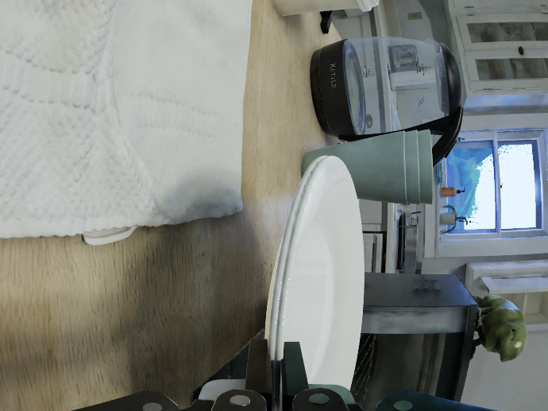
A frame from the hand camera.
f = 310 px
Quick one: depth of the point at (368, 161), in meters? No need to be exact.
0.34 meters or so.
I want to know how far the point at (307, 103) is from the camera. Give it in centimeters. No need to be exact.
Looks like 42 centimeters.
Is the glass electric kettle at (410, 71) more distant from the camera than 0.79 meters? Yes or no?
No.
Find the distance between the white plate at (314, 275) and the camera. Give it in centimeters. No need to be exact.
Close to 17 centimeters.
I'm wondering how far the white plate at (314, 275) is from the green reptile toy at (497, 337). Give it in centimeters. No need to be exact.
They're about 19 centimeters apart.
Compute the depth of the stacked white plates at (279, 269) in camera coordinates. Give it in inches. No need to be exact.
The stacked white plates at (279, 269) sits about 4 inches away.
